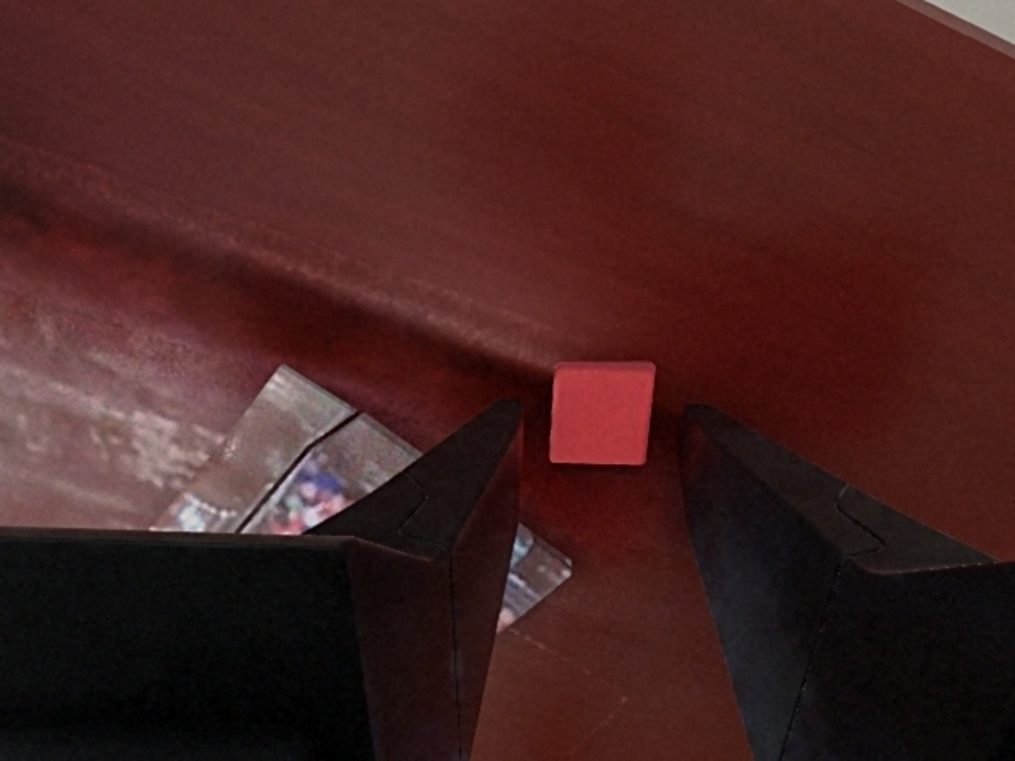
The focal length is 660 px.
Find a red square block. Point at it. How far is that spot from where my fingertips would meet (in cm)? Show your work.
Where the fingertips would meet: pixel (601, 430), depth ≈ 11.3 cm
Red square block: pixel (583, 417), depth ≈ 11.0 cm
Ahead = object depth - fingertip depth = 11.0 - 11.3 = -0.3 cm
Right of the fingertips ≈ -0.3 cm
Down from the fingertips ≈ -0.2 cm
Total distance = sqrt(ahead^2 + right^2 + down^2) = sqrt((-0.3)^2 + (-0.3)^2 + (-0.2)^2) = 0.5 cm
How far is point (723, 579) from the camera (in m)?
0.090
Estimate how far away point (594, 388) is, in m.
0.109
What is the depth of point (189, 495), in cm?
11.9
